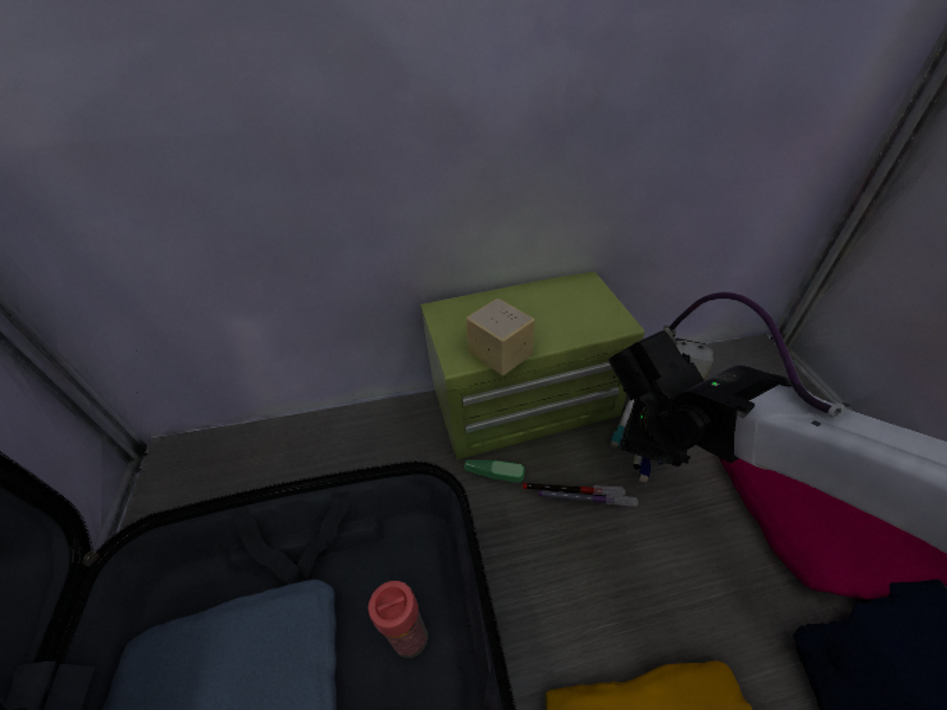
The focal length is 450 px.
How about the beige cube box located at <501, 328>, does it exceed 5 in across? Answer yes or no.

No.

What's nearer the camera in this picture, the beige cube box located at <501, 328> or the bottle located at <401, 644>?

bottle

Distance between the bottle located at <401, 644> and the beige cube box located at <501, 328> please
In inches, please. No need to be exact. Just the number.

14

